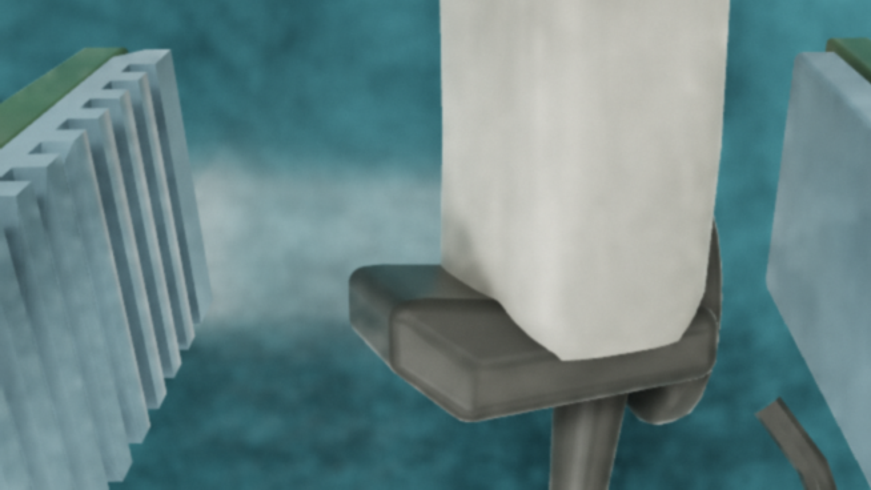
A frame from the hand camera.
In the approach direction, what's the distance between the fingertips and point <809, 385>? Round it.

7cm

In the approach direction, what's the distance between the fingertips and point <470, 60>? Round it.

2cm

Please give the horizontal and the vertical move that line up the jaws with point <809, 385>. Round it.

6cm to the right; 7cm down

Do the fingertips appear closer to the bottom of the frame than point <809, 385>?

no

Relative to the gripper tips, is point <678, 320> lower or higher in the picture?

lower

